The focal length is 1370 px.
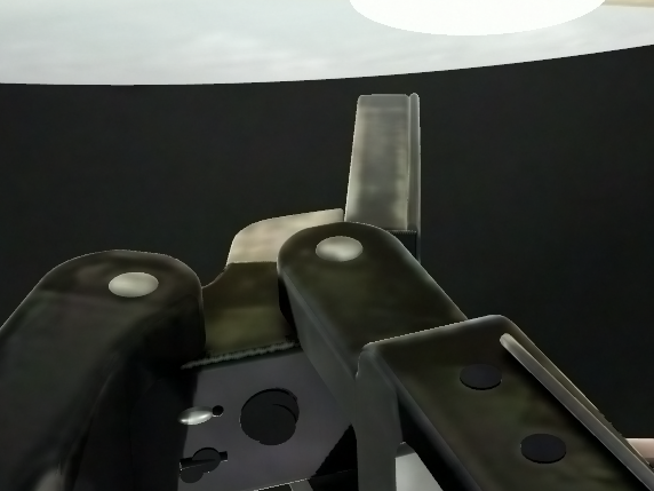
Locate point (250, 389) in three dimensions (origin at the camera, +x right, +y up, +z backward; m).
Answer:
(-0.007, -0.013, -0.122)

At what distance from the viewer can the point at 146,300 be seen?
117 mm

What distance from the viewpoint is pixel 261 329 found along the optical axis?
0.12 metres

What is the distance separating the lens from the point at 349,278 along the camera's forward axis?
120 millimetres

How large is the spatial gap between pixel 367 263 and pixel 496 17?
0.10 meters

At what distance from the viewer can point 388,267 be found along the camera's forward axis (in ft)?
0.40

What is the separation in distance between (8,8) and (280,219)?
43.1 cm

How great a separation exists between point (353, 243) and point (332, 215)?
0.02 meters

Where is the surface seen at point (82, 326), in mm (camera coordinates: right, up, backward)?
(-20, -7, -114)

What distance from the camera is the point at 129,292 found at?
0.388ft

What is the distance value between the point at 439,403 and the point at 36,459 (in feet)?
0.09

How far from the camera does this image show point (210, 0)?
0.54 meters

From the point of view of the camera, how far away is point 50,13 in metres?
0.55

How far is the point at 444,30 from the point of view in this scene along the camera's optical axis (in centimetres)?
22.0

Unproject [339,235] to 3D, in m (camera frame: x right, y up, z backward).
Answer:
(0.001, 0.001, -0.127)

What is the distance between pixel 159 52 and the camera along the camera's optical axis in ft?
2.00
